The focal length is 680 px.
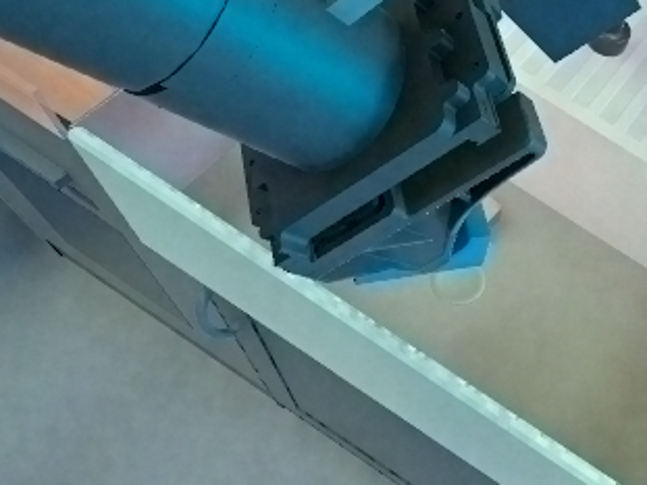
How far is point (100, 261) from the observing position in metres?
0.81

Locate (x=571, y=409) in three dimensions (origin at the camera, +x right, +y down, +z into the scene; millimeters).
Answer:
(145, 99, 374)

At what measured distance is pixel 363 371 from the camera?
0.37m

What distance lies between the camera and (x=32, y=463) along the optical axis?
87.2 centimetres

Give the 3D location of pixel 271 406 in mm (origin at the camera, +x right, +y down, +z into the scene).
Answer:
(-39, 196, 863)

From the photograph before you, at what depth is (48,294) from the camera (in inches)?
38.19

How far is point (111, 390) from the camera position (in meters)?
0.90

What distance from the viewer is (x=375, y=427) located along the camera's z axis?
597 mm

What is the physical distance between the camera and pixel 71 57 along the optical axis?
18.2cm

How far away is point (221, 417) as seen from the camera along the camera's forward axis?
0.87 m

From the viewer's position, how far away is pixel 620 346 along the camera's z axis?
1.272 feet
